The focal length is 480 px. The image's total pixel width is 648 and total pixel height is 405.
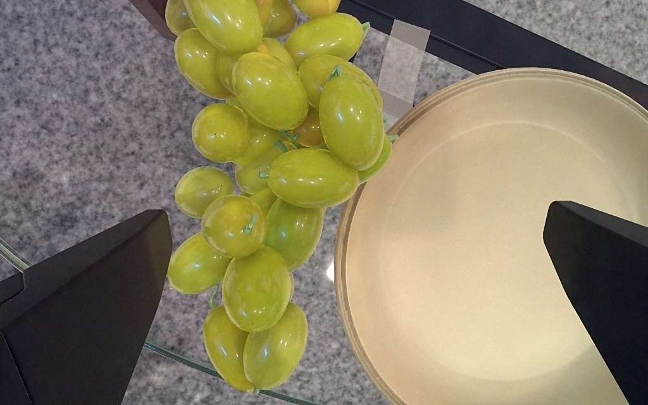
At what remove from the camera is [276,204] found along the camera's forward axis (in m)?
0.171

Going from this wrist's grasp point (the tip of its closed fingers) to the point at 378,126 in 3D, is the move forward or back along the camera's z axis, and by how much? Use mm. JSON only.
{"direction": "forward", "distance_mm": 40}

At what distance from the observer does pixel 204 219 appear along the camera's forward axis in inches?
6.01

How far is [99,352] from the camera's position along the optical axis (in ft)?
0.260

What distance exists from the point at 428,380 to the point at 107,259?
0.731 ft

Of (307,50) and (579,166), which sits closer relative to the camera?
(307,50)

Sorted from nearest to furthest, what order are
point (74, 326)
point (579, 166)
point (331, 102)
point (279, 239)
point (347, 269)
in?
point (74, 326) < point (331, 102) < point (279, 239) < point (347, 269) < point (579, 166)

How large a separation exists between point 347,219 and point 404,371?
91 mm

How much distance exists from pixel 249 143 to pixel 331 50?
0.047 m

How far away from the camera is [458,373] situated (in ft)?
0.882

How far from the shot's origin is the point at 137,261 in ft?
0.298

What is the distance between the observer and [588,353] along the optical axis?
0.272 m

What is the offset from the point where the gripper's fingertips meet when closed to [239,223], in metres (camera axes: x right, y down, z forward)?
(-0.033, 0.001, 0.032)

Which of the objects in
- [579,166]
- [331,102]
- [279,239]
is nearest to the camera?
[331,102]

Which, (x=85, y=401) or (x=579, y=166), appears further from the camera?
(x=579, y=166)

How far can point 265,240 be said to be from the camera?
173 millimetres

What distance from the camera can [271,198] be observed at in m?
0.177

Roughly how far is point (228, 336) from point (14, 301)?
0.116m

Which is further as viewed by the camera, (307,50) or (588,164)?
(588,164)

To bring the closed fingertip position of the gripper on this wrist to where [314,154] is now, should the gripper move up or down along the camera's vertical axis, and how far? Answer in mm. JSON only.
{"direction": "up", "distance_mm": 21}

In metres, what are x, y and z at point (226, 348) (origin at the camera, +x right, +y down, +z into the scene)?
(-0.035, 0.053, 0.175)

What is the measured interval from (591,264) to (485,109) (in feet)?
0.591

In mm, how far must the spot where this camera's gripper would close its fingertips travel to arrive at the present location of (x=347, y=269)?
125

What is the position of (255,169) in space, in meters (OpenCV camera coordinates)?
(-0.026, -0.012, 0.180)

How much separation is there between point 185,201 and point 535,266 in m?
0.196

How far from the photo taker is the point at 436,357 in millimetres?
268

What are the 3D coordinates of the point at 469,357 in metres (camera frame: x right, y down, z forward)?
(0.082, 0.087, 0.270)
